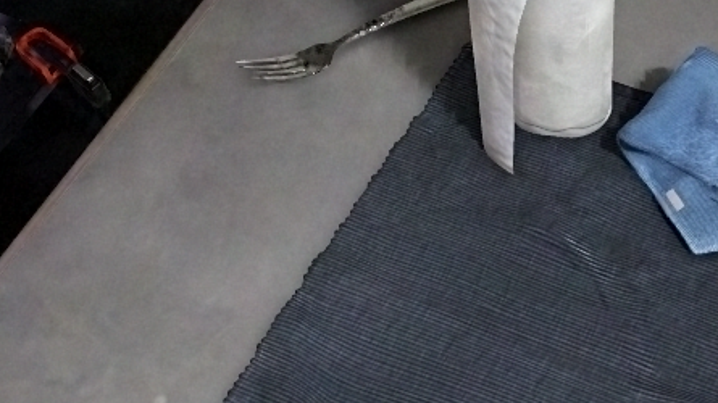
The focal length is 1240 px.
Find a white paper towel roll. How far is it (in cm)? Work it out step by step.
Pixel: (536, 49)
Edge pixels: (475, 70), (611, 70)
Size in pixels = 611 − 475 = 136 px
Real size ≈ 9.0 cm
Depth = focal length × real size ÷ size in pixels = 1240 × 9.0 ÷ 136 = 82.1 cm
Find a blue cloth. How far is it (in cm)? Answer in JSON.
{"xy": [710, 184], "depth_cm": 77.9}
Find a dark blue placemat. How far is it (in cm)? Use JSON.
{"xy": [441, 361], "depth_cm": 76.1}
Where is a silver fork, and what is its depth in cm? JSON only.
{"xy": [320, 55], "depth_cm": 89.6}
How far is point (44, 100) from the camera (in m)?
0.941
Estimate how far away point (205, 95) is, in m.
0.892
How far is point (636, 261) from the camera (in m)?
0.781
